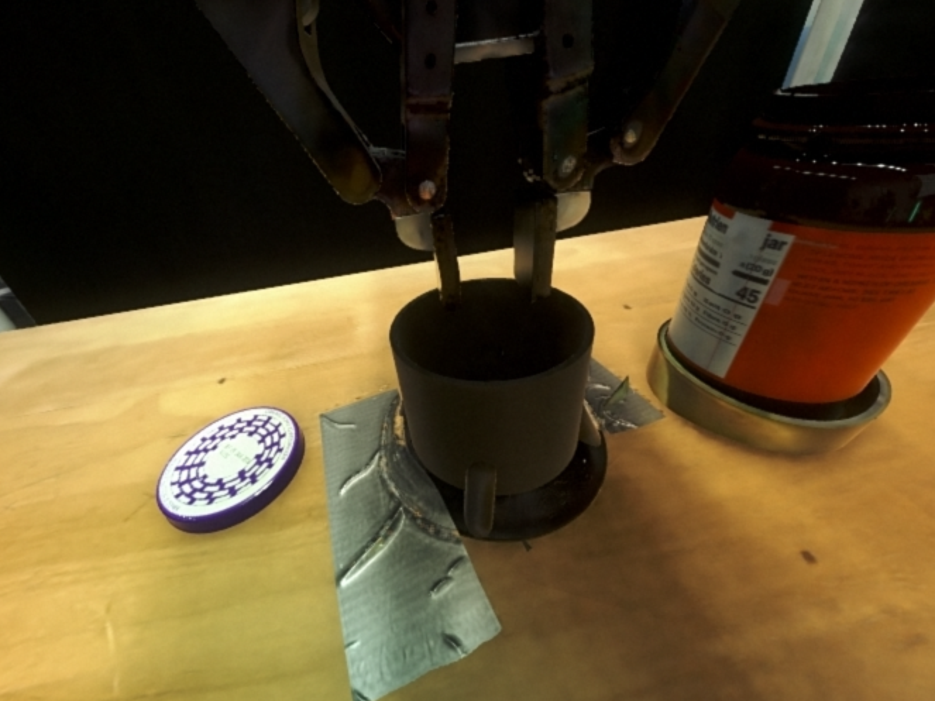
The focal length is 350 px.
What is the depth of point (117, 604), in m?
0.130
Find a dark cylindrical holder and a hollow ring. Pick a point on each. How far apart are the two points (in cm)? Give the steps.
Dark cylindrical holder: pixel (539, 429), depth: about 12.2 cm
Hollow ring: pixel (804, 437), depth: about 14.0 cm
Offset in the image plane: about 11.3 cm
Depth offset = 14.0 - 12.2 = 1.8 cm
Straight-line distance = sqrt(offset in the image plane^2 + depth offset^2) = sqrt(11.3^2 + 1.8^2) = 11.4 cm
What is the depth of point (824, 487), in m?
0.137
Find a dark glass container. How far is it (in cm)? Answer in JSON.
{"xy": [811, 215], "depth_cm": 11.1}
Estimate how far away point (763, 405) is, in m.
0.146
